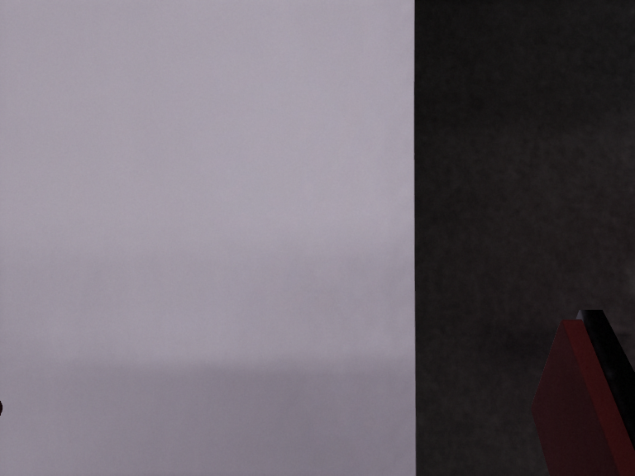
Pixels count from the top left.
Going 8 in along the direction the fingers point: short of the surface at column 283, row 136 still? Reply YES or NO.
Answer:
NO
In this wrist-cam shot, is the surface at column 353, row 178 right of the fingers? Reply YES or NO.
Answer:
YES
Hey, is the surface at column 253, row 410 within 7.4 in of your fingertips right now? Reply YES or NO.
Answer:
YES
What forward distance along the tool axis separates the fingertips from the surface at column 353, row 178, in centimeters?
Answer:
9.9 cm
